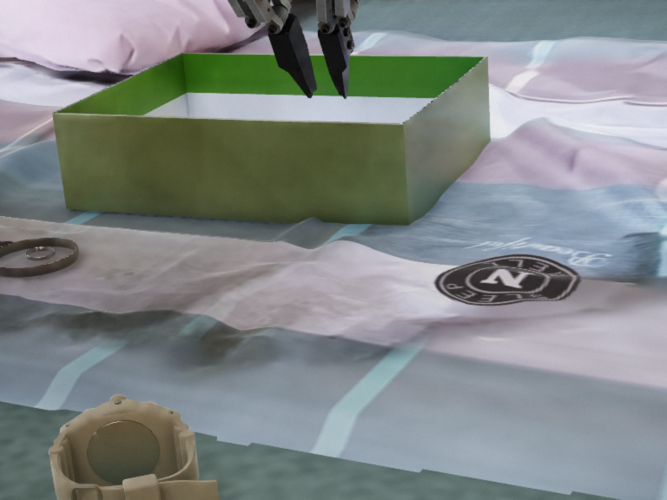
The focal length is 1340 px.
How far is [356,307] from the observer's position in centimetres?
75.6

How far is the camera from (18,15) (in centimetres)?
140.6

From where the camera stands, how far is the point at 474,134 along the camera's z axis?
1.014 meters

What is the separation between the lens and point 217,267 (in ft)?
2.791

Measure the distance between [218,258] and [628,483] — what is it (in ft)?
1.196

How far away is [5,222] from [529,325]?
424 millimetres

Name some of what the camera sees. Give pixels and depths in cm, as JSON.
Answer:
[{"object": "silver bangle", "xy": [4, 271], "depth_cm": 86.1}, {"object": "open green box", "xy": [194, 108], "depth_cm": 114.9}]

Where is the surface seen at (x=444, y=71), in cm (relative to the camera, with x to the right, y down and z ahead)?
(8.7, -14.1, 105.2)

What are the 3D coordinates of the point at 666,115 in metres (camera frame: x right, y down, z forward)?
(0.275, -0.111, 1.102)

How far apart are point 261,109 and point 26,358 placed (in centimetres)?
44.4

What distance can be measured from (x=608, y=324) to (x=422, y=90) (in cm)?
38.7

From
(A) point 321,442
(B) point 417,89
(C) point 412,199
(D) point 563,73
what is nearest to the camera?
(A) point 321,442

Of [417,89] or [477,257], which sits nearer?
[477,257]

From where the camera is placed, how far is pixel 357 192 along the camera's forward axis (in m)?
0.894

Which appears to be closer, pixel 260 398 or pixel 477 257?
pixel 260 398

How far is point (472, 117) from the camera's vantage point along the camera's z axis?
3.302ft

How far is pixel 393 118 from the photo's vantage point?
1.082 m

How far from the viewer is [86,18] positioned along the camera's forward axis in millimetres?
1367
